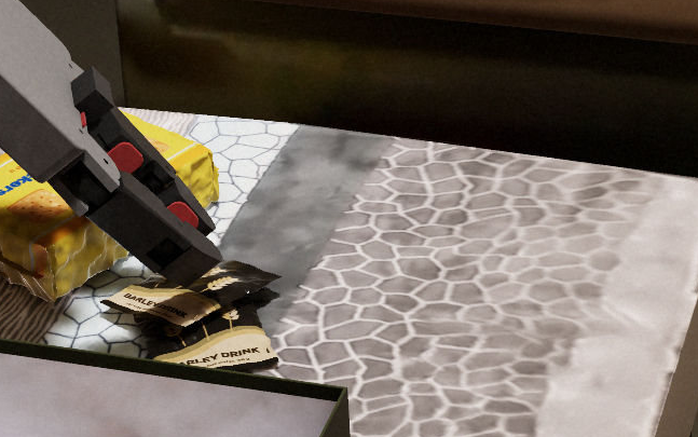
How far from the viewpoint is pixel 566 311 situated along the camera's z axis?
7.534 ft

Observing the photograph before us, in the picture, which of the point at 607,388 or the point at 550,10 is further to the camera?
the point at 550,10

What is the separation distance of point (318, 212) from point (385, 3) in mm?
625

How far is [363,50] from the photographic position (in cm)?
310.2

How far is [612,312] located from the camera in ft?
7.520

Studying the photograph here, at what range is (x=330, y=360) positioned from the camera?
2251 millimetres

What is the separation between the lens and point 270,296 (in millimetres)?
2336

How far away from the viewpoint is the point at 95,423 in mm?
2099

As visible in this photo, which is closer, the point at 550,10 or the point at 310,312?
the point at 310,312

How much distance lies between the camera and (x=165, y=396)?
6.777 ft

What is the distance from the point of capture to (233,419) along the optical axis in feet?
6.750

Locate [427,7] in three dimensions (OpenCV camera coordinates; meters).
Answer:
(0.087, -0.233, 3.010)

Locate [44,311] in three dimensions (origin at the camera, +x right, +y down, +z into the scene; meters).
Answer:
(-0.260, 0.079, 2.332)

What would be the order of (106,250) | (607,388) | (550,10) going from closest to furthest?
(607,388) → (106,250) → (550,10)

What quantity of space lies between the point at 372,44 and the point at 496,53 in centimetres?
14.5

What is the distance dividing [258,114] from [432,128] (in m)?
0.210

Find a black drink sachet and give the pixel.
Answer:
(238, 282)

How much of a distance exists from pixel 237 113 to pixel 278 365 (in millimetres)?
983
